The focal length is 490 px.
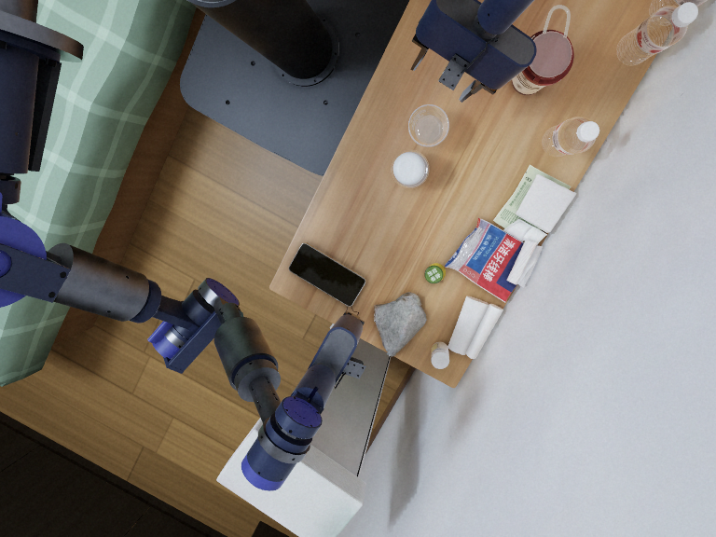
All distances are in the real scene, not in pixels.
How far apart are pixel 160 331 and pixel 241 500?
152.8 cm

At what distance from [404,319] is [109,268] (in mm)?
576

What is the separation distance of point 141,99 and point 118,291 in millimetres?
966

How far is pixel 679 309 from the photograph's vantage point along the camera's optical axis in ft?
1.522

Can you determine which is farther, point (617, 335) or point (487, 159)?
point (487, 159)

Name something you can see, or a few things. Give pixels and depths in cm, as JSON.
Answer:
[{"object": "black phone", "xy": [307, 268], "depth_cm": 109.5}, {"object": "water bottle", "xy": [662, 34], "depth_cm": 77.1}, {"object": "white roll", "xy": [490, 322], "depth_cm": 102.7}, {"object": "clear drinking cup", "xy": [426, 134], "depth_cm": 100.9}, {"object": "grey cloth", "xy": [389, 320], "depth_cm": 107.5}]

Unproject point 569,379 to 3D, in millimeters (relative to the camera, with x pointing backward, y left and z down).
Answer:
(-610, -268, 141)

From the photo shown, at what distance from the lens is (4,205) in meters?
0.555

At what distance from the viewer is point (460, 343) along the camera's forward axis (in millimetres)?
1050

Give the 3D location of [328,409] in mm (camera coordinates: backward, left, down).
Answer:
(-1091, 62, 310)

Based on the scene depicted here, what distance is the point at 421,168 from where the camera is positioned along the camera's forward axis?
93.1 cm

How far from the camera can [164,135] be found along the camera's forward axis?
1.791m

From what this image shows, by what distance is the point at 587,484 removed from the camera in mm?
465

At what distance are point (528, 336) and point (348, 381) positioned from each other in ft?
1.850

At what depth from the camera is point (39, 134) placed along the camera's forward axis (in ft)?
1.858

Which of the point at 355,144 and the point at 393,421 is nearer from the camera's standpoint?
the point at 355,144

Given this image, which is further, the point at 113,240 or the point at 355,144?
the point at 113,240

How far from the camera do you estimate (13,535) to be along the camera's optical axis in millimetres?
1740
